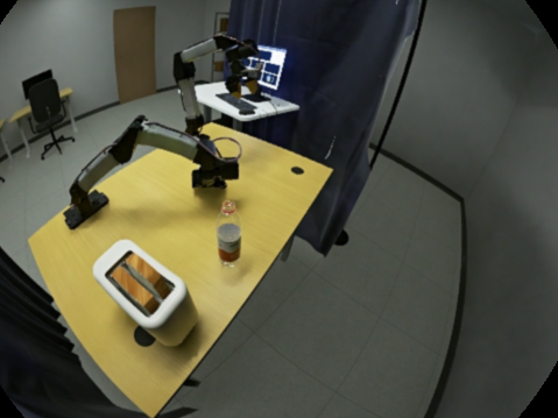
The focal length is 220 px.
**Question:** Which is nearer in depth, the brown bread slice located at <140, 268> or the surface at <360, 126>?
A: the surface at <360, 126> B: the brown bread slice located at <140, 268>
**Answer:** B

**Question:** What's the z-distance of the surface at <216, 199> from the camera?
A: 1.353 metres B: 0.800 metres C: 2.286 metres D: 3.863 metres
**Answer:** B

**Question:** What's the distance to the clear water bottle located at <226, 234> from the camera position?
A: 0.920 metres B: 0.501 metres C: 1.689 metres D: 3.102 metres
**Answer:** B

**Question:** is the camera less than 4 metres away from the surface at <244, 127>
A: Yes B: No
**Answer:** A

